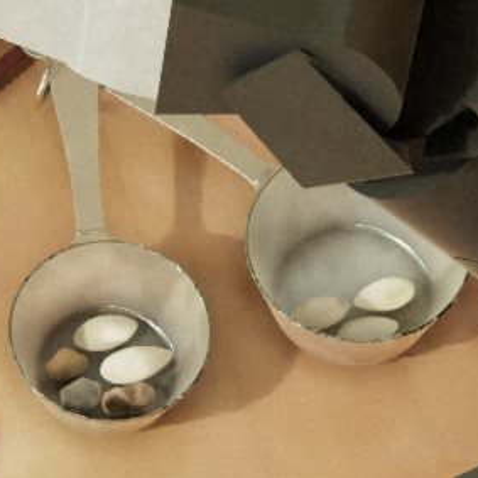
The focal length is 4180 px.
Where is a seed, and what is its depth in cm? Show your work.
Pixel: (98, 340)
Edge pixels: (74, 333), (133, 333)
Apparent size = 133 - 74 = 59 px
True size: about 1.8 cm
Distance from the camera = focal length * true size / apparent size = 4180 * 1.8 / 59 = 127.5 cm
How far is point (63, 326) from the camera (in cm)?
130.1
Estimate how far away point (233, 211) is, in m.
1.328
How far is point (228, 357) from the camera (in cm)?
130.3
